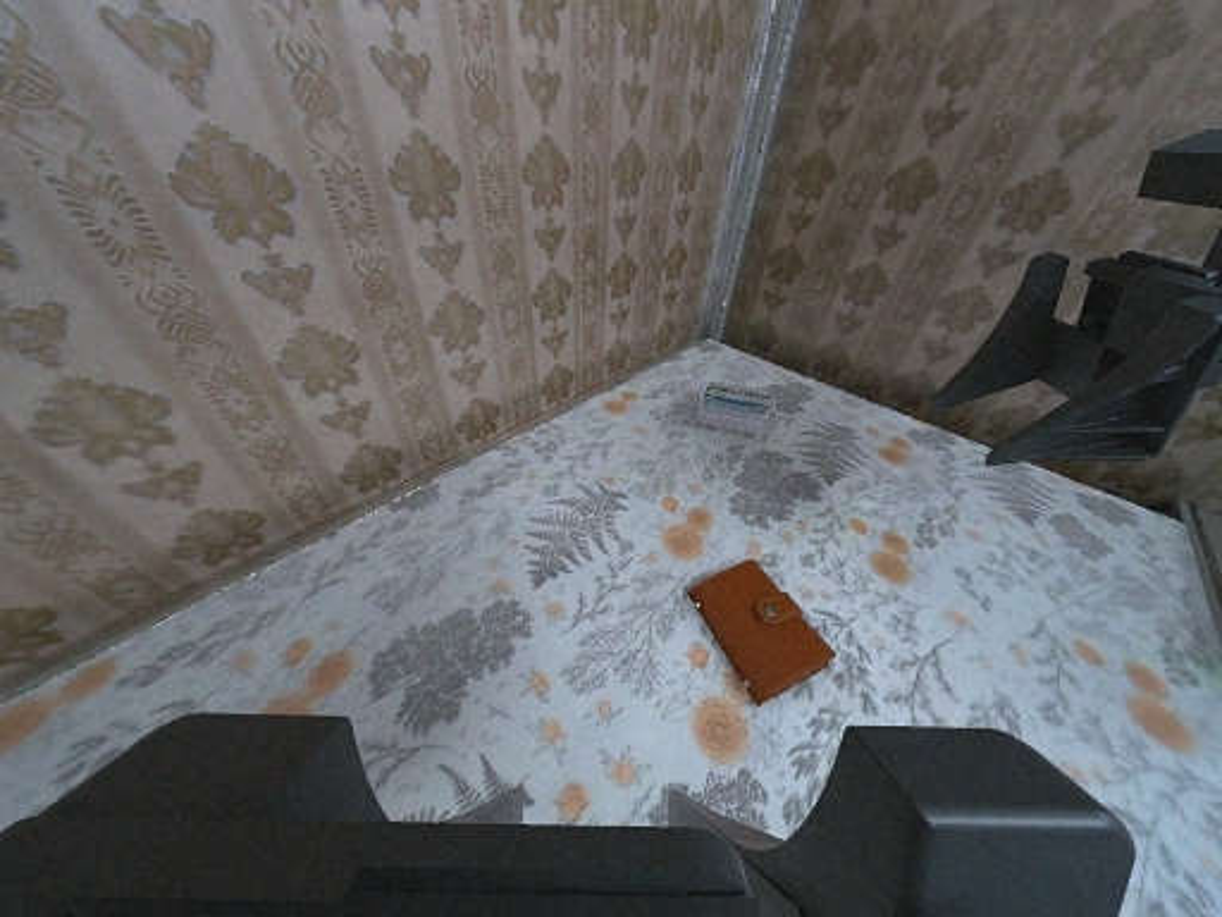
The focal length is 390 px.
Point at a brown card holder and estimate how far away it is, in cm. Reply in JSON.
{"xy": [731, 605], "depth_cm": 34.8}
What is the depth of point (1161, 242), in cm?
44.0
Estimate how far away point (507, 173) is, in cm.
40.6
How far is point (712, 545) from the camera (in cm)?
42.2
